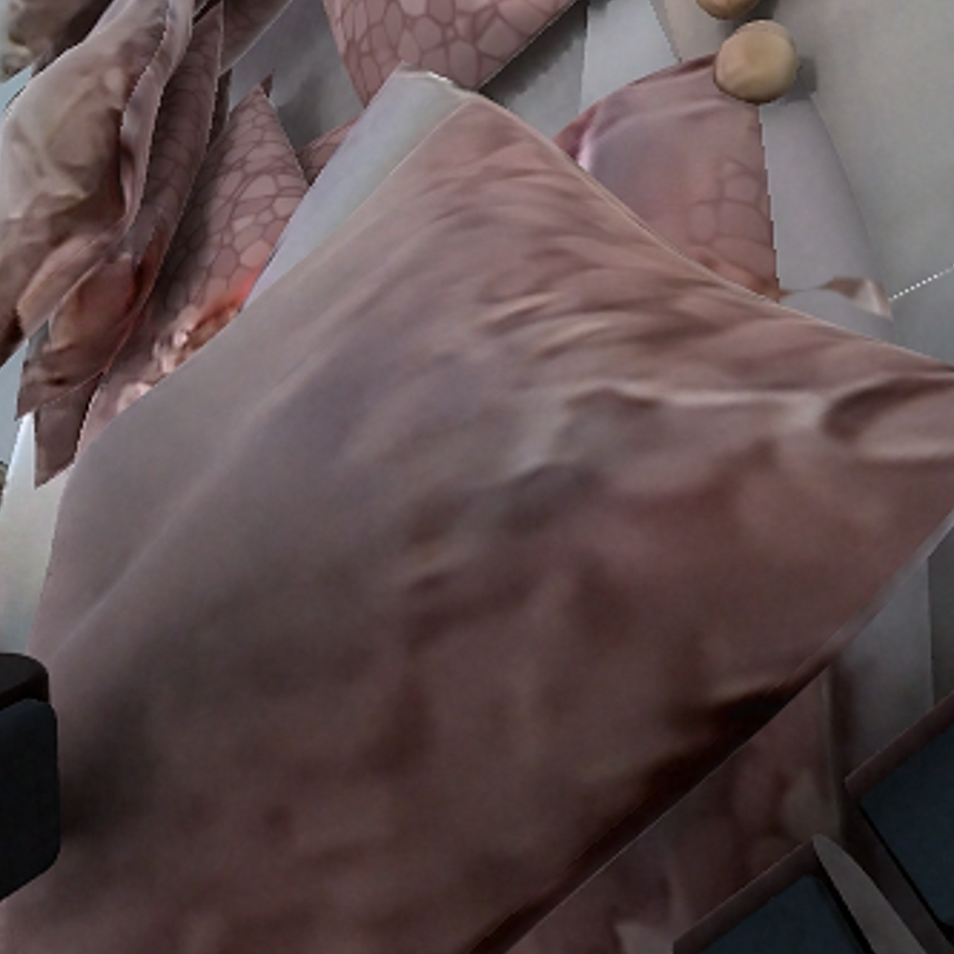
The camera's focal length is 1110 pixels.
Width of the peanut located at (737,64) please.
Around 0.017 meters
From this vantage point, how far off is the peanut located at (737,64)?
Around 0.236 meters
